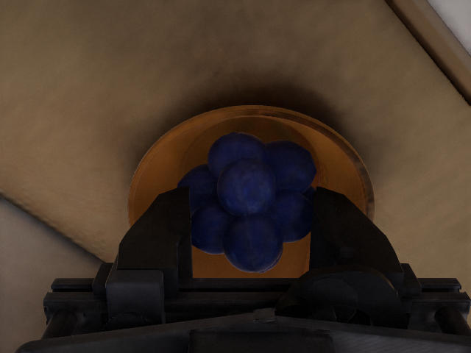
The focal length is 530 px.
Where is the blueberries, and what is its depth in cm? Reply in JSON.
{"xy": [260, 215], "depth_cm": 15.3}
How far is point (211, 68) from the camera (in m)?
0.172
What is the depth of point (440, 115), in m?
0.177
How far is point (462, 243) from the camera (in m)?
0.207
